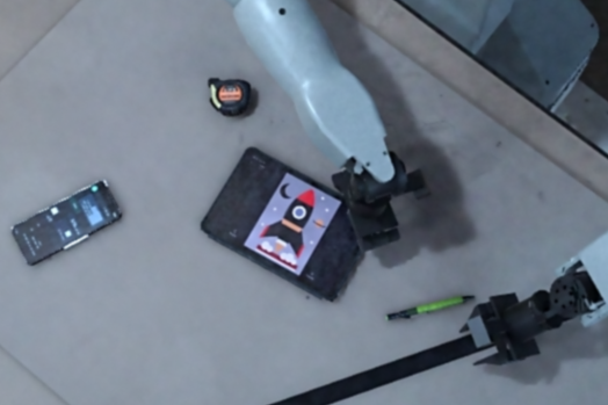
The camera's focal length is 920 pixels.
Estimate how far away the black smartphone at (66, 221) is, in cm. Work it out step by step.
Actual size ≈ 17.5 cm
Edges: (18, 248), (113, 197)
Size in the image = √((113 − 18)² + (248 − 197)²) = 108 px
Distance from the camera = focal length × actual size / size in the image = 920 × 17.5 / 108 = 149.1 cm
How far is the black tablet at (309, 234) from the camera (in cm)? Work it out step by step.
Actual size ≈ 25.8 cm
Edges: (222, 187), (356, 260)
Size in the image = √((356 − 222)² + (260 − 187)²) = 153 px
Distance from the camera = focal length × actual size / size in the image = 920 × 25.8 / 153 = 155.1 cm
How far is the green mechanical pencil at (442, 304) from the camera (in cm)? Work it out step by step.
Actual size ≈ 14.9 cm
Edges: (386, 319), (474, 297)
Size in the image = √((474 − 386)² + (319 − 297)²) = 91 px
Distance from the camera = focal length × actual size / size in the image = 920 × 14.9 / 91 = 150.6 cm
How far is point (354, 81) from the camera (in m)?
1.317
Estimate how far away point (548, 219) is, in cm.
156.0
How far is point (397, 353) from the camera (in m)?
1.503
